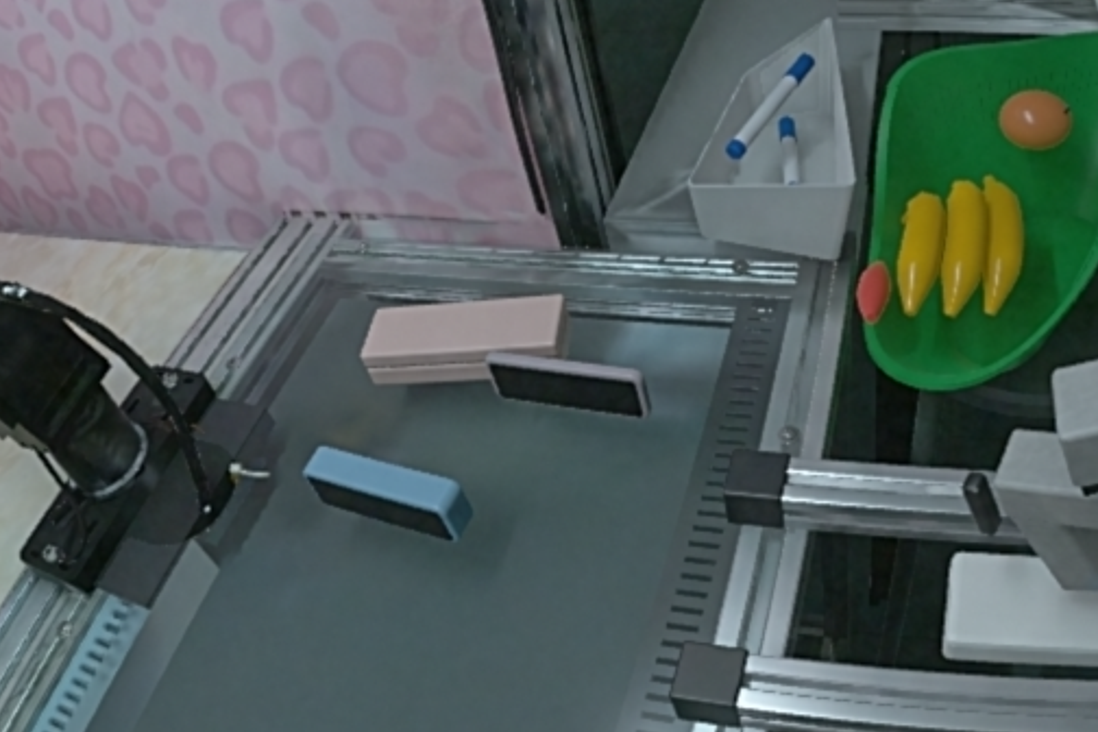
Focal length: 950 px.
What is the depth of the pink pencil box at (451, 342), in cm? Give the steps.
Real size ~ 14.9 cm
Edges: (361, 349), (570, 333)
Size in the image = sqrt((570 - 361)**2 + (349 - 333)**2) = 210 px
Distance from the camera = focal length * real size / size in the image = 950 * 14.9 / 210 = 67.4 cm
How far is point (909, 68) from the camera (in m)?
0.73
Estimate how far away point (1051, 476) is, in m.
0.34
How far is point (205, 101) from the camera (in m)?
0.81
